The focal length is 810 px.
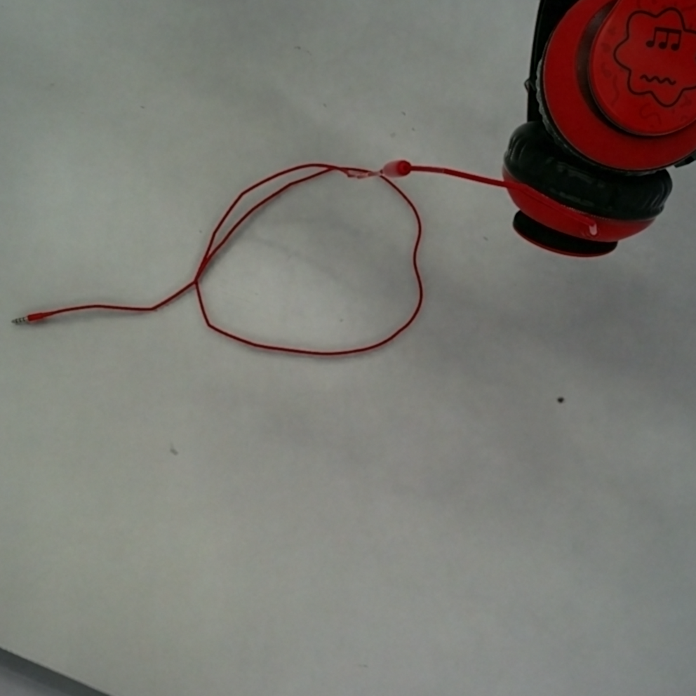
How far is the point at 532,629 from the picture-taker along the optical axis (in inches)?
23.53

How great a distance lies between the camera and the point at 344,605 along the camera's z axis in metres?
0.590

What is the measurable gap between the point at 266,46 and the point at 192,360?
0.307 m

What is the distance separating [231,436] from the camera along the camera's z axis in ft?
2.041

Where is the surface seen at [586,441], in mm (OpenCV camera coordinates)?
(191, 75, 647)

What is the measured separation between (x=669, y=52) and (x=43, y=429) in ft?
1.611

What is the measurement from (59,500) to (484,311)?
0.366 meters

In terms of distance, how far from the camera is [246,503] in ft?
1.992

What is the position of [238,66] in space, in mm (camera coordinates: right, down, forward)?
(-99, -255, 728)

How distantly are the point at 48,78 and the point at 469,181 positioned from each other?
14.98 inches

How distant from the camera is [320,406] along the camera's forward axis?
636 mm

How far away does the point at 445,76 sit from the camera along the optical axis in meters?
0.746

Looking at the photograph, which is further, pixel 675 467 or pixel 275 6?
pixel 275 6

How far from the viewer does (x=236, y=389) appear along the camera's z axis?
0.634 meters

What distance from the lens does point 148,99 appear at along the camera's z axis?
709mm

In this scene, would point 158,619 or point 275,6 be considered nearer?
point 158,619

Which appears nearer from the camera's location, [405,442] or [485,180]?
[485,180]

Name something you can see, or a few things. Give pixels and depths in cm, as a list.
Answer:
- red headphone cable (389, 170): 41.7 cm
